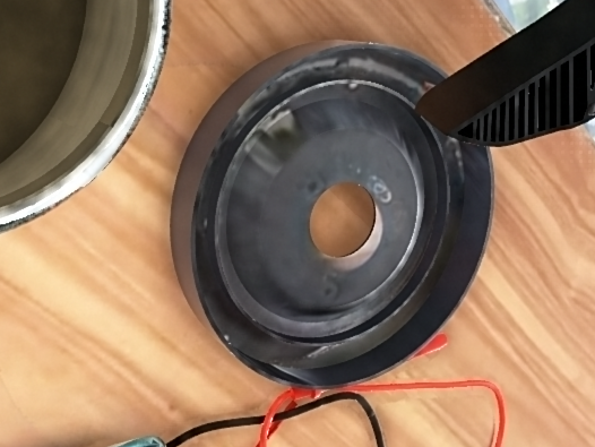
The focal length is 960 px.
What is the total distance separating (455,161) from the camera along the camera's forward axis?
18.27 inches

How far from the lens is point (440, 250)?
1.554ft

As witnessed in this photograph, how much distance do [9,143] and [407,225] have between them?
7.42 inches

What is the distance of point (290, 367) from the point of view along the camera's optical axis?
44.6 cm

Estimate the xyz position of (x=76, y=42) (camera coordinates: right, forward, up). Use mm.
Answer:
(-79, 347, 64)

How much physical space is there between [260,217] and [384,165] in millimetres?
64

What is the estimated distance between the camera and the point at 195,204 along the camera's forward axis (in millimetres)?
382

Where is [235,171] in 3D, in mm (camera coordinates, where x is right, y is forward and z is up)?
(-26, 410, 22)

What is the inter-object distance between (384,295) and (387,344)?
24mm

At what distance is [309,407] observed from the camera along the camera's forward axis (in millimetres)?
459

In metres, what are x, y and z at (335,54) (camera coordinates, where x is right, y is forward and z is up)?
(0.016, 0.419, 0.072)

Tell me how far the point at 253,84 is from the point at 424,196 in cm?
11.5

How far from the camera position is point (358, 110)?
42.9cm

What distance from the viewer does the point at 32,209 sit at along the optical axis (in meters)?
0.198

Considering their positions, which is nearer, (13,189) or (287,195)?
(13,189)

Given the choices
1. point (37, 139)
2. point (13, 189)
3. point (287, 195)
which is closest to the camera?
point (13, 189)

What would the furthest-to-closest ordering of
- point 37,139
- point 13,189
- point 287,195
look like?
point 287,195, point 37,139, point 13,189

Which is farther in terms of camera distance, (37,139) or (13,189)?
(37,139)

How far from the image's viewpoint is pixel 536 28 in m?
0.294

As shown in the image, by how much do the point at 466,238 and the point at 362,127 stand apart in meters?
0.086

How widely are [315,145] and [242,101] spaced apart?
45 mm

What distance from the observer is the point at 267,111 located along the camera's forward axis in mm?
404
